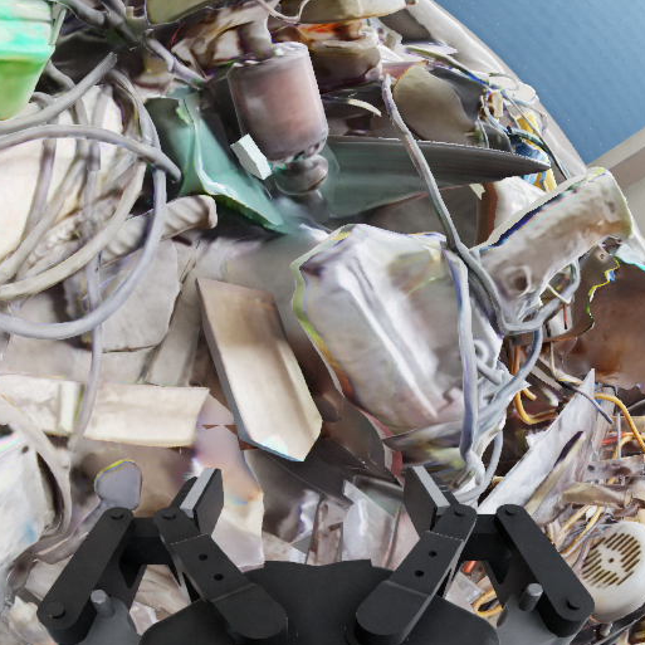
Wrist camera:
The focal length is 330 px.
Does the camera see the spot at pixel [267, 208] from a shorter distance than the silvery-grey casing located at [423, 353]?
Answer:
Nope
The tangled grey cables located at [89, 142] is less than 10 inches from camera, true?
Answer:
Yep
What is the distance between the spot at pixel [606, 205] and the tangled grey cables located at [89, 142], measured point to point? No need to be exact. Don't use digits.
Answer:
Thirteen inches
